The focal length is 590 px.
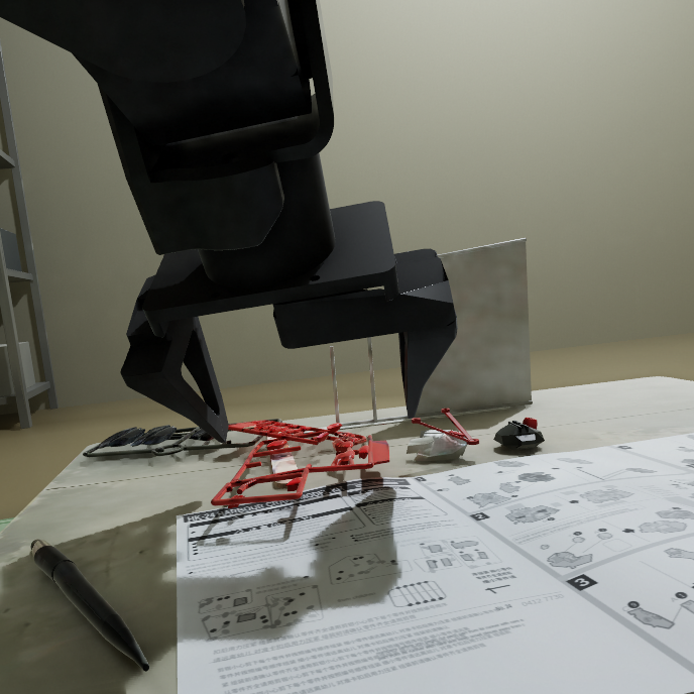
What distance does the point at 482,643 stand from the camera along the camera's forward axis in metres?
0.16

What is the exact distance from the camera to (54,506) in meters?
0.31

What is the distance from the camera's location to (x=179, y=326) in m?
0.28

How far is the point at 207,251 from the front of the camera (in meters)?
0.23

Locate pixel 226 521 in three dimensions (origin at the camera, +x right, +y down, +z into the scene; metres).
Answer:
(-0.058, 0.083, 0.268)

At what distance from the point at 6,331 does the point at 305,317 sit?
76.63 inches

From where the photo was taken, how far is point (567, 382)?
1900 mm

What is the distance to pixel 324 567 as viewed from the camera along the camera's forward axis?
214mm

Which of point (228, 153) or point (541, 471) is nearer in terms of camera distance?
point (228, 153)

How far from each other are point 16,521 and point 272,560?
0.16m

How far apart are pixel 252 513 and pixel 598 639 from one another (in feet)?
0.53

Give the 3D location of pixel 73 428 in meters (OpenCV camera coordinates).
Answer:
(-0.883, 0.266, 1.806)

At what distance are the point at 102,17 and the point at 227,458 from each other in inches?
11.50

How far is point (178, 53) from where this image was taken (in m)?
0.15

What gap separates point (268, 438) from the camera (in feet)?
1.39

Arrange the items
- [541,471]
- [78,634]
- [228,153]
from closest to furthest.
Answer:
1. [78,634]
2. [228,153]
3. [541,471]

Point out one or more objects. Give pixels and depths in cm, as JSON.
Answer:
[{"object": "black hobby knife", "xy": [82, 597], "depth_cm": 18.2}, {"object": "instruction manual", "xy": [493, 554], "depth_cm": 21.7}, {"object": "red parts runner", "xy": [298, 483], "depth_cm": 26.6}, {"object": "dark grey parts runner", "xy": [200, 434], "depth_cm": 40.8}]

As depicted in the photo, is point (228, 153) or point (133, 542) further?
point (133, 542)
